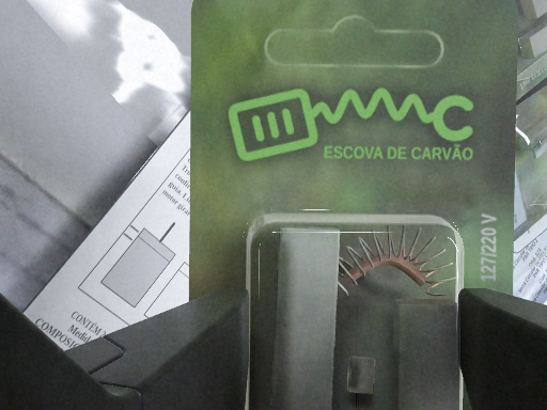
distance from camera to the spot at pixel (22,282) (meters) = 0.198
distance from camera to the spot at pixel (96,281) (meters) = 0.197
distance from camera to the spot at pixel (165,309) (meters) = 0.209
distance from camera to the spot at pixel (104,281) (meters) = 0.198
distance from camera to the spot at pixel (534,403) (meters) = 0.075
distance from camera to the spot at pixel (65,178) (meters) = 0.202
